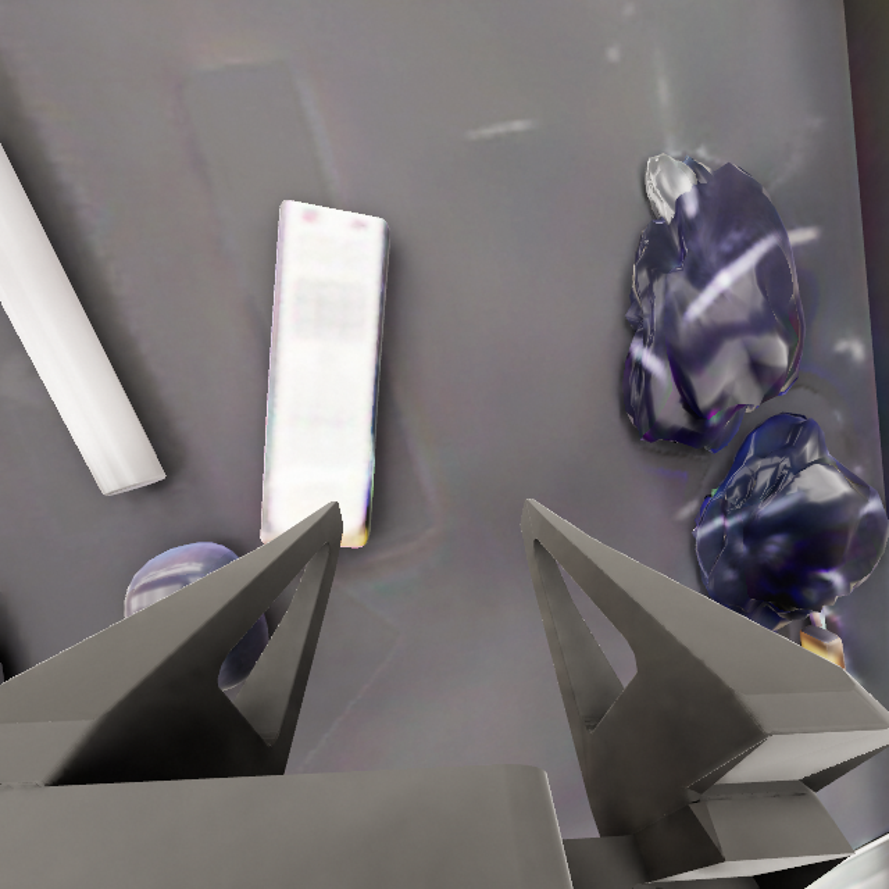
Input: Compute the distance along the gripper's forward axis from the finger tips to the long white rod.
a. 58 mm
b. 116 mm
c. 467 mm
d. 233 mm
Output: a.
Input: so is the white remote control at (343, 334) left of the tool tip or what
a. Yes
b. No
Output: a.
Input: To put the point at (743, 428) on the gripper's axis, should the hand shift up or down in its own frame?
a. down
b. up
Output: a.
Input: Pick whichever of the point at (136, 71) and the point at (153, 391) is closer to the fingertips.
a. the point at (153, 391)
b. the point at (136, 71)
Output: a.
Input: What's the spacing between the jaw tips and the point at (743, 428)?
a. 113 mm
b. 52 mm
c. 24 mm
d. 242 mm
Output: d.
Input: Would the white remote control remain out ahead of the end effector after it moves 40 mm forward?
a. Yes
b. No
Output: a.
